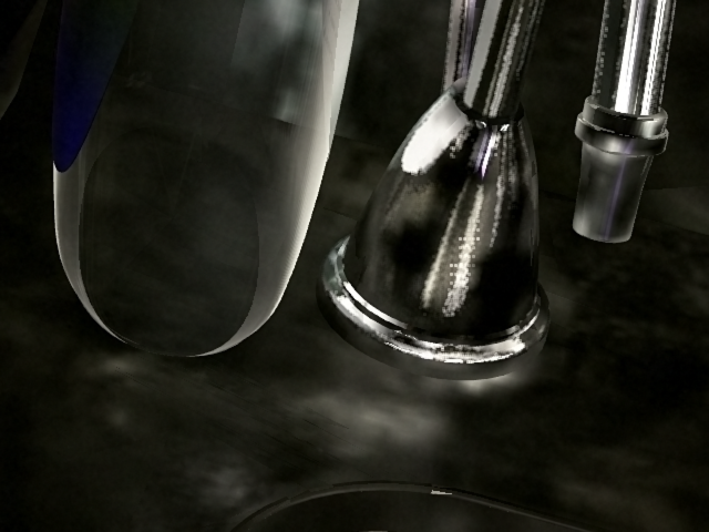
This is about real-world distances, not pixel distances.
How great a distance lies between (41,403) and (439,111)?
9.7 cm

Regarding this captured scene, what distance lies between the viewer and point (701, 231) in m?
0.63

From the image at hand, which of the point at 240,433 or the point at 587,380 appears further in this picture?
the point at 587,380

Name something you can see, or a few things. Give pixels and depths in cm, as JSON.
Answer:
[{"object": "small faucet", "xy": [472, 269], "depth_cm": 55.9}]

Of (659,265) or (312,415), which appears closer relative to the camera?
(312,415)

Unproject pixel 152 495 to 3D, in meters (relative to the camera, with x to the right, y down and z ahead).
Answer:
(-0.037, 0.042, 0.518)

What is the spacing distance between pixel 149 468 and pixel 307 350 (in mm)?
54

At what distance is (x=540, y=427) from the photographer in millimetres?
559

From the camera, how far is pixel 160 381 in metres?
0.55

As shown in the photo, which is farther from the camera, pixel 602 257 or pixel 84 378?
pixel 602 257

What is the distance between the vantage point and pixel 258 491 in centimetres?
52.5

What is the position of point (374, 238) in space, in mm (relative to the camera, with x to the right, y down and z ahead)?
(4, -5, 566)

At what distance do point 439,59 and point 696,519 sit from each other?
13.1 centimetres

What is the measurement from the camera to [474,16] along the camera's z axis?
56.1 centimetres

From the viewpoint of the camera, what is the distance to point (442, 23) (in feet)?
2.02

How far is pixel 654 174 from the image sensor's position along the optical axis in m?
0.62

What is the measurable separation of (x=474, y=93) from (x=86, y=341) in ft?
0.29

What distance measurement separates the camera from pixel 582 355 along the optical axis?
58.2 centimetres
